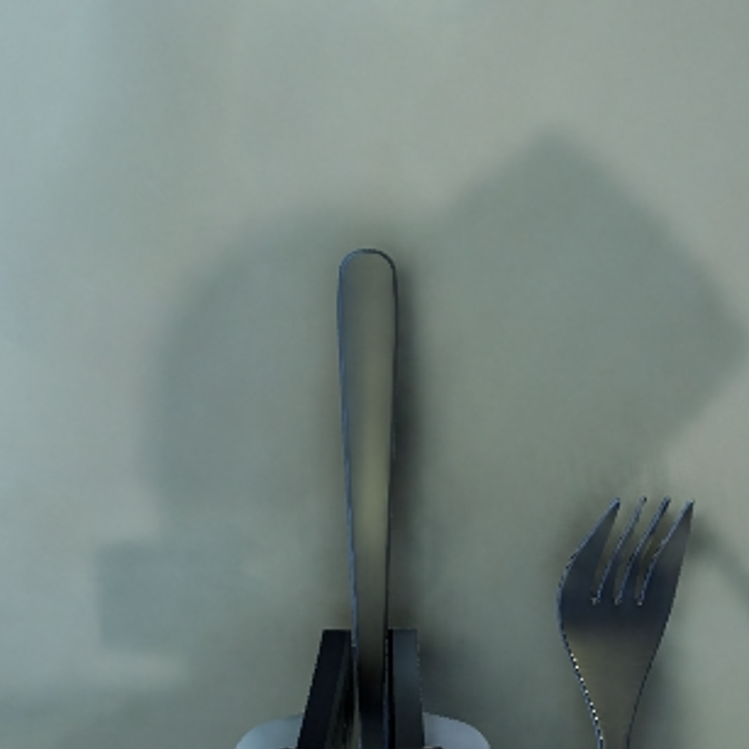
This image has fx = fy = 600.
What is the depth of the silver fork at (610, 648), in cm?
14.7
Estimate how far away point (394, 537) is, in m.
0.15
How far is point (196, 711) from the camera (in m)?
0.16
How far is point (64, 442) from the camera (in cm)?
14.3
